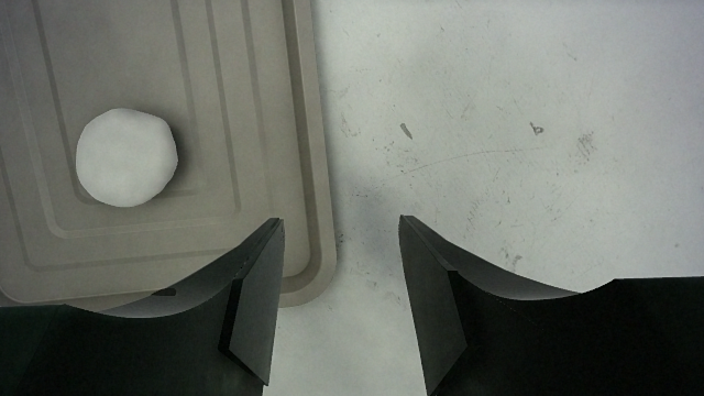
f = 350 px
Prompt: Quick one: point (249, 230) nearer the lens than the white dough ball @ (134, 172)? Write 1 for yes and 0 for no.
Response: 0

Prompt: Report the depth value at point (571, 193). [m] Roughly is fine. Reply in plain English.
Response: 0.26 metres.

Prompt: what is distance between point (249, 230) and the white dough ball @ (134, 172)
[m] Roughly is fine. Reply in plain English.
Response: That's roughly 0.08 metres.

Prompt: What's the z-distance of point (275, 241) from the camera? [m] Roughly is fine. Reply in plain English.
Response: Roughly 0.13 metres from the viewpoint.

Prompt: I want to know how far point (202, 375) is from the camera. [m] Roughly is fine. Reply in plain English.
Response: About 0.07 metres.

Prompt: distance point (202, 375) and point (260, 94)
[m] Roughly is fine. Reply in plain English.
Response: That's roughly 0.20 metres.

